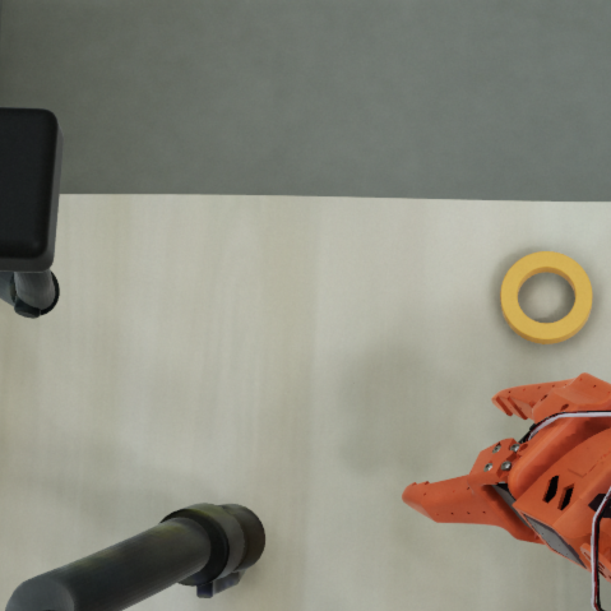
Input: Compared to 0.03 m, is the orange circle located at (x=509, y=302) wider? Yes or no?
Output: Yes
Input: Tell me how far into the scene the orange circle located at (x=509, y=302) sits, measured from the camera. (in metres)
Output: 1.59 m
